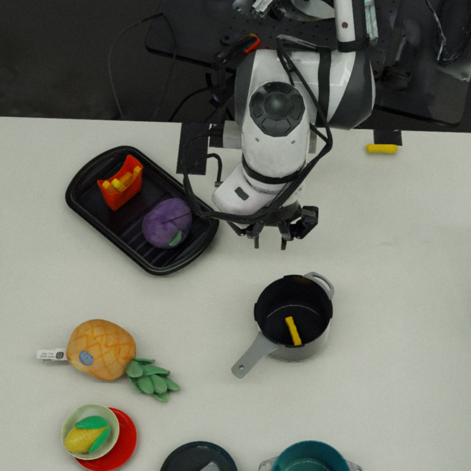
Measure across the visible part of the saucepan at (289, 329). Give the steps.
Actual size ≈ 11.7 cm
Edges: (254, 316), (324, 342)
Apparent size = √((324 - 254)² + (342 - 316)²) = 75 px
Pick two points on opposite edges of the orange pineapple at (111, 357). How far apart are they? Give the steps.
Actual size ≈ 8.1 cm
Edges: (105, 380), (121, 327)
Apparent size = √((121 - 105)² + (380 - 327)²) = 55 px
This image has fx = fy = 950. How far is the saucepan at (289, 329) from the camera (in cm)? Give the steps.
Depth = focal length · actual size / apparent size = 950 · 11.7 / 75 = 148.2 cm
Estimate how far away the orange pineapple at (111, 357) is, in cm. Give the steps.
Depth = focal length · actual size / apparent size = 950 · 8.1 / 55 = 139.9 cm
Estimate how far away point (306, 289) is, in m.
1.48
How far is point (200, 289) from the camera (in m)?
1.52
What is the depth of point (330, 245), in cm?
157.6
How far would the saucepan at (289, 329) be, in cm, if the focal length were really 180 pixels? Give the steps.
Depth = focal length · actual size / apparent size = 180 · 11.7 / 75 = 28.1 cm
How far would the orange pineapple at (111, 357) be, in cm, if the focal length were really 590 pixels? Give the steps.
Depth = focal length · actual size / apparent size = 590 · 8.1 / 55 = 86.9 cm
